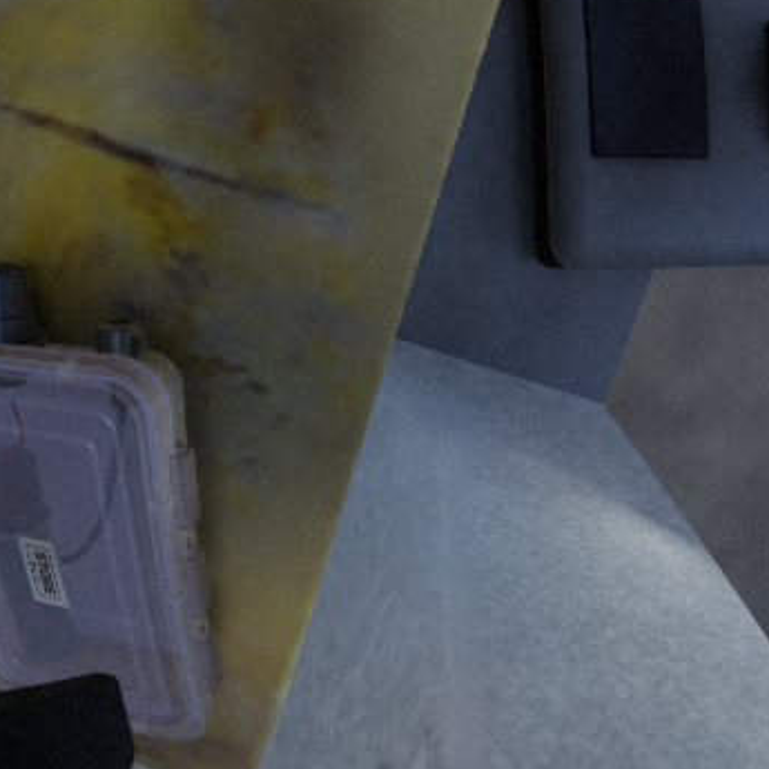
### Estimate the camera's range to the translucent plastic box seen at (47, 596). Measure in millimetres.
118 mm.

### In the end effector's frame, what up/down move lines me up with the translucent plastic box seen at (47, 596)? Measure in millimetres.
15 mm down.

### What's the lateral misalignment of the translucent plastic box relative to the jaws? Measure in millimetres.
94 mm to the left.

